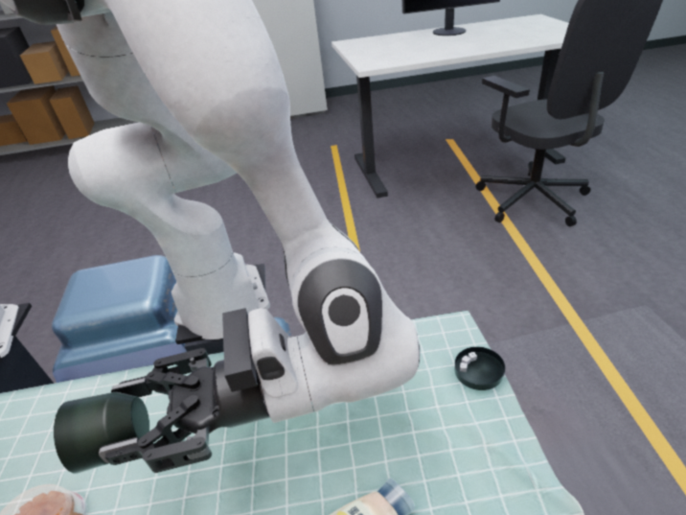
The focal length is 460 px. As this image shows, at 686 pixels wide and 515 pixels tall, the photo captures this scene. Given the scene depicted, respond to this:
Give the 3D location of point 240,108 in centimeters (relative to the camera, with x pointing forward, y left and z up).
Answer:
(39.8, 8.4, 12.1)

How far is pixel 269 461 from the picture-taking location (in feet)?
2.18

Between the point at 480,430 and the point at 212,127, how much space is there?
1.806 ft

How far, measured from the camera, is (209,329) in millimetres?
877

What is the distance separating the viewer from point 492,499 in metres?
0.58

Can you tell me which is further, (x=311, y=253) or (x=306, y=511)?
(x=306, y=511)

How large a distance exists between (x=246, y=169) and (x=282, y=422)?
0.41 metres

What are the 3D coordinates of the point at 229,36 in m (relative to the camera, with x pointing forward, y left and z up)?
(0.380, 0.087, 0.169)

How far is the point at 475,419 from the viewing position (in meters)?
0.68

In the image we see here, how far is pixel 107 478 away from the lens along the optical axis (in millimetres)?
677

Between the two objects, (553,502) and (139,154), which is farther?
(139,154)

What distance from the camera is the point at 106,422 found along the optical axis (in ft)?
1.55

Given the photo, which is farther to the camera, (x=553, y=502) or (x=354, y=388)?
(x=553, y=502)

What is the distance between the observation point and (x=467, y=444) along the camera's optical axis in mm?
649

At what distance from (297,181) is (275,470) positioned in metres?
0.41

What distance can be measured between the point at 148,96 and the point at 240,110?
273mm

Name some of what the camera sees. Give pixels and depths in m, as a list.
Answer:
- black round dice tray (487, 373): 0.743 m
- black round container (117, 417): 0.477 m

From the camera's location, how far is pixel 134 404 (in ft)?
1.64
